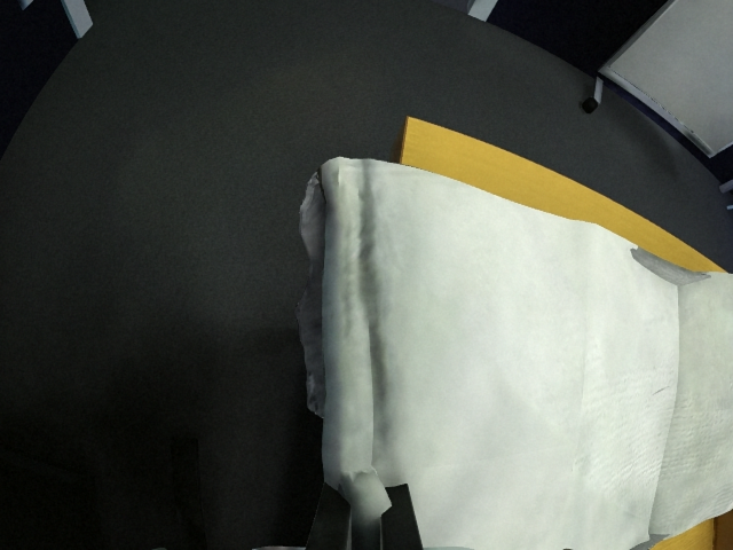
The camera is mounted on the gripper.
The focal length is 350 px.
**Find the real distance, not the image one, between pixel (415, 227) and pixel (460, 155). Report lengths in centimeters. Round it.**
12

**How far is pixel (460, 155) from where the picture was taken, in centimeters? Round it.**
20

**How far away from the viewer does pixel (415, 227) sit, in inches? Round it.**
4

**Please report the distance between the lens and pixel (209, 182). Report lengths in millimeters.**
917

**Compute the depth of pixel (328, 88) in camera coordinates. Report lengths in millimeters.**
1090

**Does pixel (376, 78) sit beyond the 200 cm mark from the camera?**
nope

